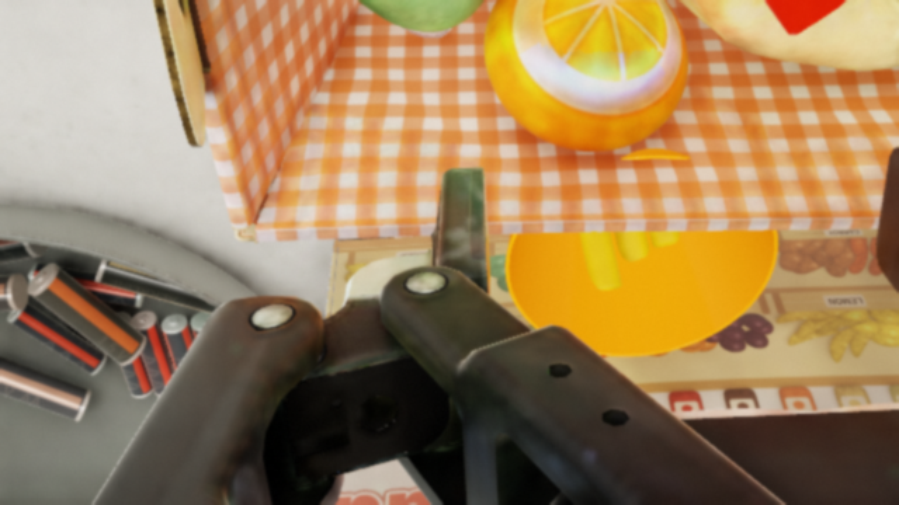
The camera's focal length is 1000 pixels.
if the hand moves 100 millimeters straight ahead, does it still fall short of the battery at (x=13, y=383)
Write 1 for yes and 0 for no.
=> 1
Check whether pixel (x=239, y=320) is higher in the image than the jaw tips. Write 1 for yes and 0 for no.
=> 0
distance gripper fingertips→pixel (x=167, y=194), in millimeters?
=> About 251 millimeters
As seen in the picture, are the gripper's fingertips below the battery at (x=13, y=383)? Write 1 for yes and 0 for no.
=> 0
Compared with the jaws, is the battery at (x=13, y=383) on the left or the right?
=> Left
